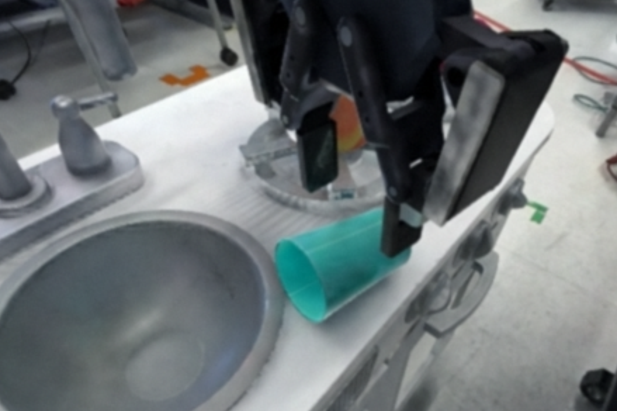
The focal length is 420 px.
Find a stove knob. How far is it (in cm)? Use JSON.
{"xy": [440, 287], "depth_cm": 31.4}
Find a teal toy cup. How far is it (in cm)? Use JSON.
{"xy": [333, 254], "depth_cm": 21.7}
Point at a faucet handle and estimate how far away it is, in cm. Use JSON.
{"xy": [79, 138], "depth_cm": 27.9}
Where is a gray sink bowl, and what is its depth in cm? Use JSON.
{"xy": [108, 314], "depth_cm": 29.1}
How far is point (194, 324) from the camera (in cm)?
30.4
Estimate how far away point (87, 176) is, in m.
0.295
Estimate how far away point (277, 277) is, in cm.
25.7
